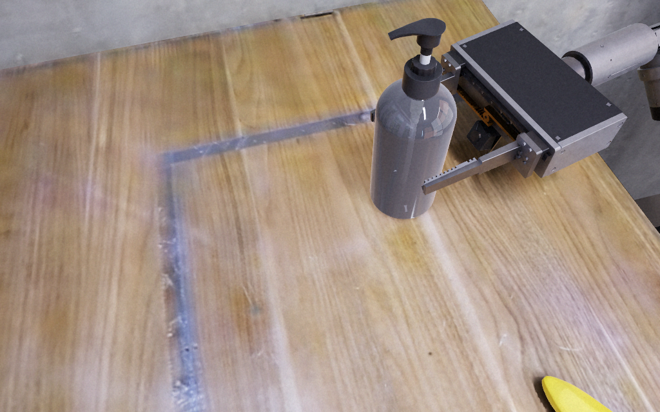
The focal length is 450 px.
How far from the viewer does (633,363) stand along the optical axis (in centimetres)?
39.4

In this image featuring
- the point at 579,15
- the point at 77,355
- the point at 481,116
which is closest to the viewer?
the point at 77,355

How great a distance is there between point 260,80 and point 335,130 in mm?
137

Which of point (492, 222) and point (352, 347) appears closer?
point (352, 347)

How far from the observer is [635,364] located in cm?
39.3

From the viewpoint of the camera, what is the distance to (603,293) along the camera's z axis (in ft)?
1.41

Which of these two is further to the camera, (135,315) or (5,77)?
(5,77)

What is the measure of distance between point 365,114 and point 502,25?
0.18 meters

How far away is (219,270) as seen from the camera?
45.5 centimetres

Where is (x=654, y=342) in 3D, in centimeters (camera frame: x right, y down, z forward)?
(28.7, 12.1, 40.3)

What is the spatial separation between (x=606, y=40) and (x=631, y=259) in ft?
0.72

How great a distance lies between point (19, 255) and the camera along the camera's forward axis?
471 mm

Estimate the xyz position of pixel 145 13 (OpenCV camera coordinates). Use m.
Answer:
(-0.256, -0.267, 0.629)

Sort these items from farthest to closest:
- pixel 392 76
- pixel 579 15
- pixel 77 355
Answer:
pixel 579 15 → pixel 392 76 → pixel 77 355

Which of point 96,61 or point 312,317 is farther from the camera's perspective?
point 96,61

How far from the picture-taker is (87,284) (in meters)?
0.45

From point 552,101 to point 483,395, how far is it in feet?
0.88

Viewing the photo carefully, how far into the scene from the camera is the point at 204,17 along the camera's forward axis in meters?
0.65

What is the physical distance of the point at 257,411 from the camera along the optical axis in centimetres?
38.1

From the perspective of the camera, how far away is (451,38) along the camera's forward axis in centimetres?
64.5

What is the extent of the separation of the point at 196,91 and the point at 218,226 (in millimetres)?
216

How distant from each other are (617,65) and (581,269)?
0.669ft

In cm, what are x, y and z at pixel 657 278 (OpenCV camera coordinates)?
(31.4, 7.0, 43.6)
